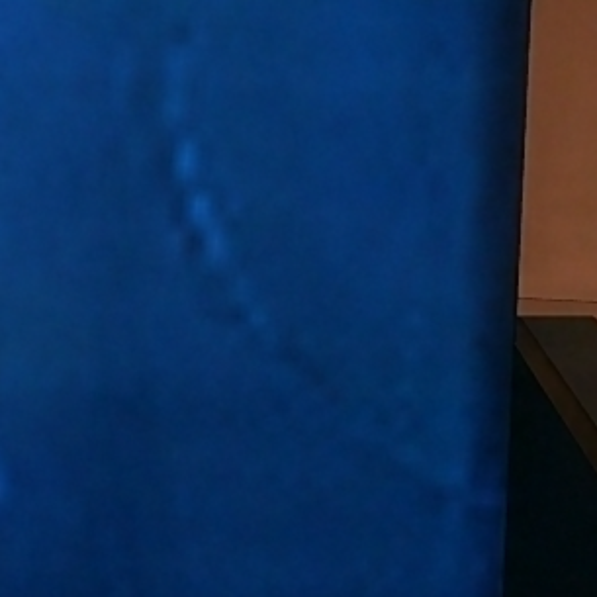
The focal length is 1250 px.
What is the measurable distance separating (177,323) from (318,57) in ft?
0.060

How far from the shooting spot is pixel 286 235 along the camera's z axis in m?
0.078

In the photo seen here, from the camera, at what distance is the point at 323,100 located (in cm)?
7.7

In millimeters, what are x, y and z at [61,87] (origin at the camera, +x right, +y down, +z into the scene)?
(-14, -13, 76)

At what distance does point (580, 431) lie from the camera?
0.068m

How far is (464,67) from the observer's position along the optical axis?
0.255ft

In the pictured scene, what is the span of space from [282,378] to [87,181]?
0.017m

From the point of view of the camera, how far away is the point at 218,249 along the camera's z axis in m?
0.078

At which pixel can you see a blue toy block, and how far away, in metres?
(155, 239), 0.078 metres

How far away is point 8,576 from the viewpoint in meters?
0.079

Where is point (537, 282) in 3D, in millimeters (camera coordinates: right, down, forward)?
(52, -3, 276)

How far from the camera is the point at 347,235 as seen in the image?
7.8 centimetres

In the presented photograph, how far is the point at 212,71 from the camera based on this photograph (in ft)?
0.252

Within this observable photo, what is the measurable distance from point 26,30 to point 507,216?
3.2cm

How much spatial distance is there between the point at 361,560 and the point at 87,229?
2.8 centimetres
